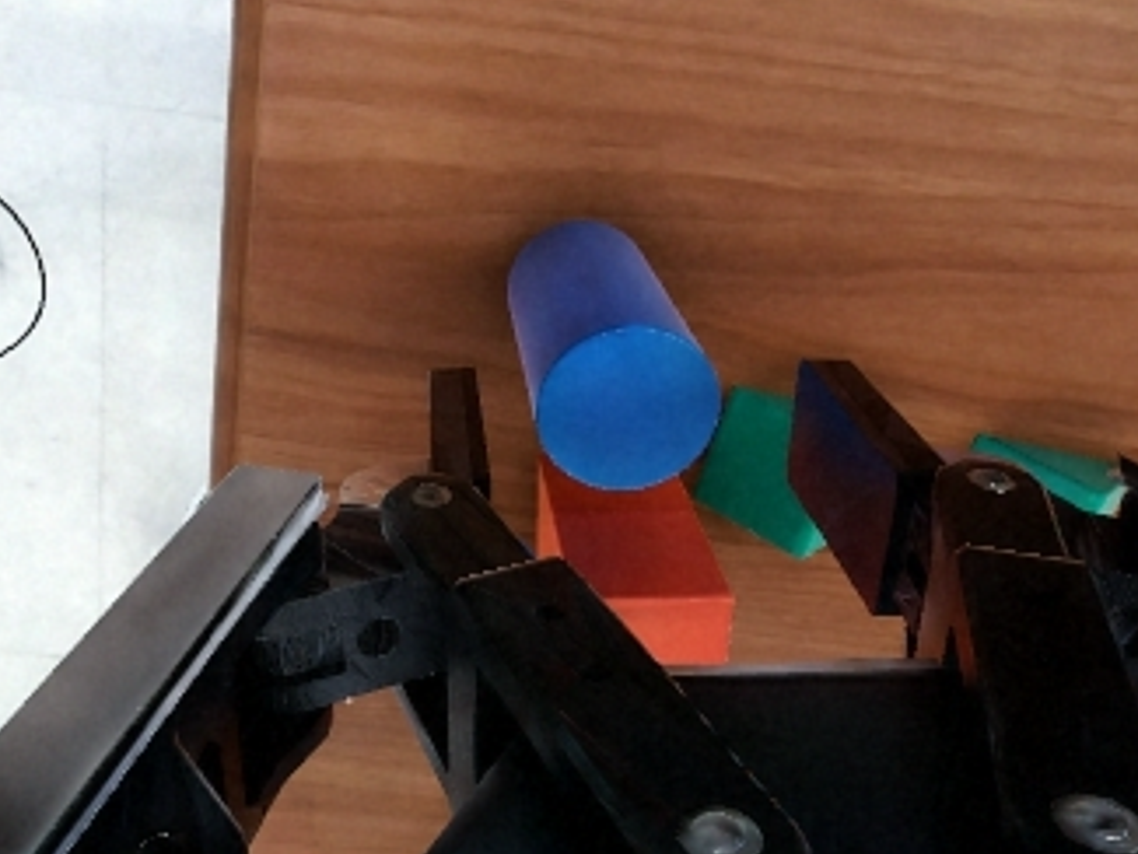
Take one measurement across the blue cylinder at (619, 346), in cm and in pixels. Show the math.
True size ≈ 2.8 cm
Opposite edges: (529, 392), (682, 316)
Size in pixels = √((682 − 529)² + (392 − 316)²) = 171 px
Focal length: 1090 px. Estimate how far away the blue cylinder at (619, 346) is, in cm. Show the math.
Depth = focal length × true size / size in pixels = 1090 × 2.8 / 171 = 17.8 cm
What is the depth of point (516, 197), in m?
0.22
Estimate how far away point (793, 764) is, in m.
0.09
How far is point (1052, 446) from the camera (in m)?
0.25
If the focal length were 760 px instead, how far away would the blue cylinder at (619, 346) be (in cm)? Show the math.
Depth = focal length × true size / size in pixels = 760 × 2.8 / 171 = 12.4 cm
